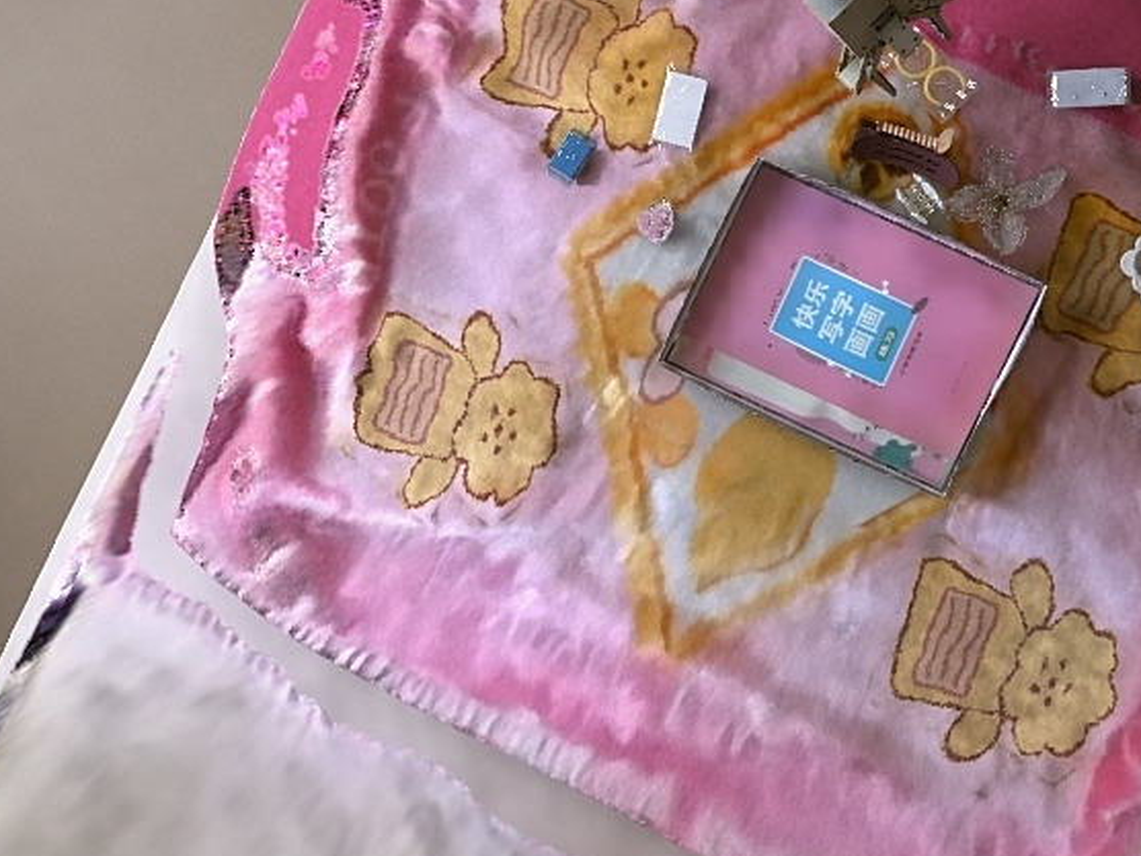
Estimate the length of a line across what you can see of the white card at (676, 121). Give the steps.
Real span ≈ 8.8 cm
Edges: (669, 151), (689, 68)
Apparent span = √((689 - 669)² + (151 - 68)²) = 85 px
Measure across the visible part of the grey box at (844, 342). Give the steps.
Real span ≈ 24.5 cm
Edges: (800, 436), (904, 215)
Apparent span = √((904 - 800)² + (436 - 215)²) = 244 px
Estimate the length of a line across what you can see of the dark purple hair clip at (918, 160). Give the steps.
Real span ≈ 11.0 cm
Edges: (853, 138), (960, 174)
Apparent span = √((960 - 853)² + (174 - 138)²) = 113 px
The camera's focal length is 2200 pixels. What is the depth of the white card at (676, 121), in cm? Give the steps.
Distance from the camera = focal length × real span / apparent span = 2200 × 8.8 / 85 = 227.8 cm
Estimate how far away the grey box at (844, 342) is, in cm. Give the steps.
Distance from the camera = focal length × real span / apparent span = 2200 × 24.5 / 244 = 220.9 cm
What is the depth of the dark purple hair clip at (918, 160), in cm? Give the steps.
Distance from the camera = focal length × real span / apparent span = 2200 × 11.0 / 113 = 214.2 cm
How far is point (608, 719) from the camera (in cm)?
225.5
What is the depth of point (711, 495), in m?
2.242
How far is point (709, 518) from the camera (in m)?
2.242
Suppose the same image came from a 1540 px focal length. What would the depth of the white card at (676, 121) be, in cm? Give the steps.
Distance from the camera = focal length × real span / apparent span = 1540 × 8.8 / 85 = 159.4 cm
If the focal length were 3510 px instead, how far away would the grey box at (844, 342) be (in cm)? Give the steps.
Distance from the camera = focal length × real span / apparent span = 3510 × 24.5 / 244 = 352.4 cm
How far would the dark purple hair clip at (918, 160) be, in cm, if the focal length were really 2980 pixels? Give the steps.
Distance from the camera = focal length × real span / apparent span = 2980 × 11.0 / 113 = 290.1 cm
